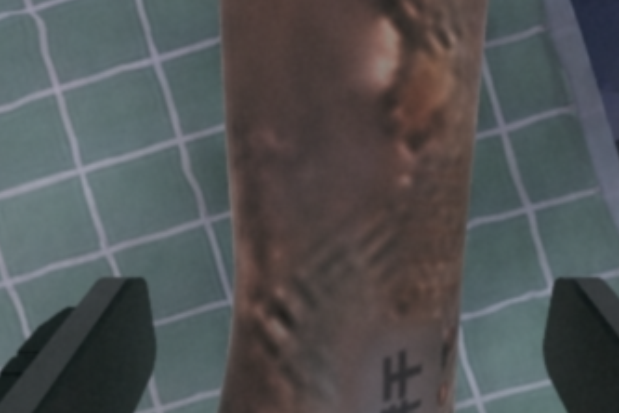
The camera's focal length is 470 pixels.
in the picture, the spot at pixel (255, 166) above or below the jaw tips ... Above.
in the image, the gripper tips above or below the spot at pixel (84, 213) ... Below.
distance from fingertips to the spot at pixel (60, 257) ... 18.4 centimeters.
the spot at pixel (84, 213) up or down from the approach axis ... Down.
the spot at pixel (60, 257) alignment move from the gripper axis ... 13.2 centimeters left, 6.3 centimeters down.
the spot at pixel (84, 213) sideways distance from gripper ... 12.1 centimeters left.
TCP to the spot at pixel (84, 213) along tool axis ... 11.8 centimeters.
